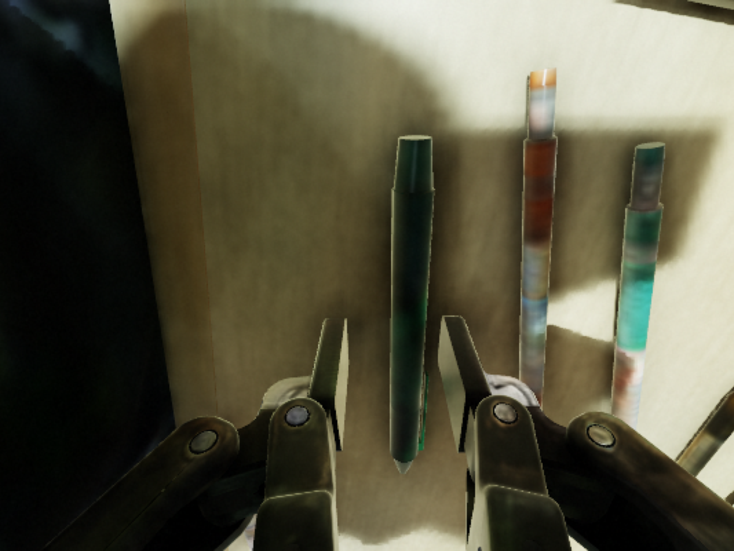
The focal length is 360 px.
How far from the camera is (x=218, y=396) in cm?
15.2

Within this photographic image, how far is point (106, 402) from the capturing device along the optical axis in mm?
127

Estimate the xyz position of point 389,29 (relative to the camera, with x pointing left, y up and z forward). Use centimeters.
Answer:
(-0.6, 6.2, 9.1)

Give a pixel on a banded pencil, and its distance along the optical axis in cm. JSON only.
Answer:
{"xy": [536, 161], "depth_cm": 9.6}

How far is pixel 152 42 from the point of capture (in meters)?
0.10

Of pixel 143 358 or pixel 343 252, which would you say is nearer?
pixel 343 252

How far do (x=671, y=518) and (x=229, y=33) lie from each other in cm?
13.8

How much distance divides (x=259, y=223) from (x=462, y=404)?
3.14 inches

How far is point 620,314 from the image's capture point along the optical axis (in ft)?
0.39

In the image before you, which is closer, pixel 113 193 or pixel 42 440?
pixel 42 440

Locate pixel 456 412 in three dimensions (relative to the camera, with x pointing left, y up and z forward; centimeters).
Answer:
(-2.5, -3.7, 9.8)

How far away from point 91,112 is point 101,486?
5.39 inches

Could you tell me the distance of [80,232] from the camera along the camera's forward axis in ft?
0.43

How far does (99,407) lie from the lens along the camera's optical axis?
0.12m

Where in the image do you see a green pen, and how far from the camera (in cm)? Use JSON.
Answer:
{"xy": [405, 273], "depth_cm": 10.9}

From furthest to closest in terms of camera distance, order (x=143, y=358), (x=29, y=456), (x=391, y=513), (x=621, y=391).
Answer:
(x=391, y=513) → (x=143, y=358) → (x=621, y=391) → (x=29, y=456)

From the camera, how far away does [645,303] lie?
112mm

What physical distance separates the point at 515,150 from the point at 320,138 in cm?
5.6

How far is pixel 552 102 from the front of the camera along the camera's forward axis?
0.09 meters
